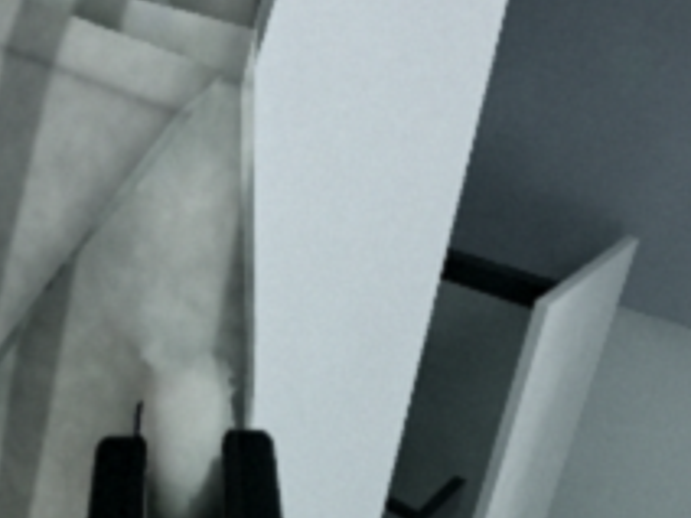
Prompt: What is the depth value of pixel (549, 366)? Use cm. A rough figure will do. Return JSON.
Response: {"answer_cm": 199}

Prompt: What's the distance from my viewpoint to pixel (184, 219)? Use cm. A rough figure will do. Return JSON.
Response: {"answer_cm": 11}

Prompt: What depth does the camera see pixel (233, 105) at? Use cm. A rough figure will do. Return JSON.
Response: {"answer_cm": 11}

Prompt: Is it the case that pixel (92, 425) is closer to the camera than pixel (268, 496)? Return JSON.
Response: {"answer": false}

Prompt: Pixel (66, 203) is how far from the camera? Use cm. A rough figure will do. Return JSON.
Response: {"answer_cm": 11}

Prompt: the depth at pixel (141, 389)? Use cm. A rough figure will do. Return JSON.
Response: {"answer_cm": 11}

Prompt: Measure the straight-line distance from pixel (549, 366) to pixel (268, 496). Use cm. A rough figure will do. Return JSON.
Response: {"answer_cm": 195}

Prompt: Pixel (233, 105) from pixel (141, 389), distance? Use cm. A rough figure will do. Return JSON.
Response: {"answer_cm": 4}

